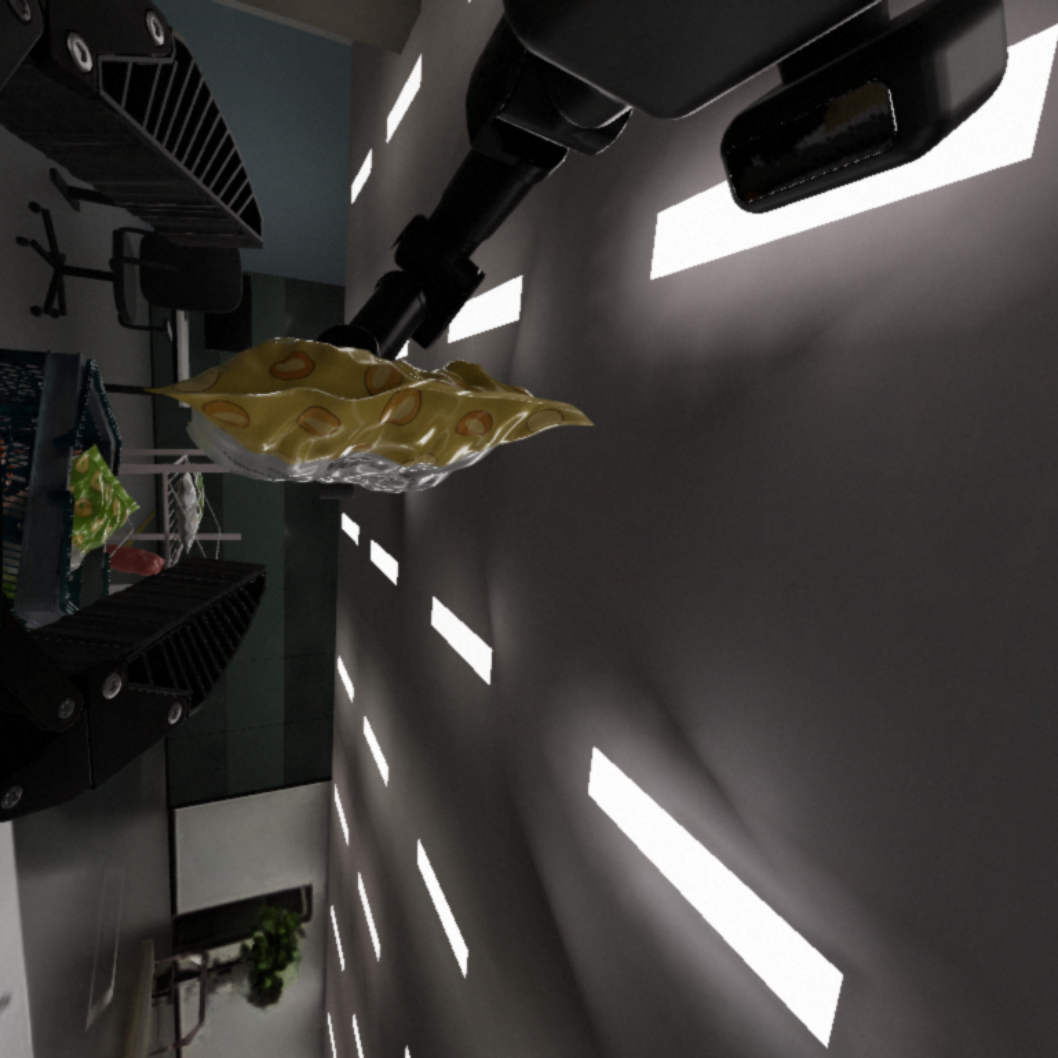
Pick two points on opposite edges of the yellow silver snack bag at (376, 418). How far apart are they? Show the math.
Real size: about 16.4 cm
Edges: (172, 397), (534, 435)
Apparent size = sqrt((534 - 172)^2 + (435 - 397)^2) = 364 px
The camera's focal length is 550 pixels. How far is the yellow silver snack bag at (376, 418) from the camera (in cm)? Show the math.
Depth = focal length * real size / apparent size = 550 * 16.4 / 364 = 24.8 cm
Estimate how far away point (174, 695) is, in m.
0.14
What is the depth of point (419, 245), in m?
0.77
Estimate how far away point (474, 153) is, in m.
0.64
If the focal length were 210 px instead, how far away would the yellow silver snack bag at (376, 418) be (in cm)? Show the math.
Depth = focal length * real size / apparent size = 210 * 16.4 / 364 = 9.5 cm
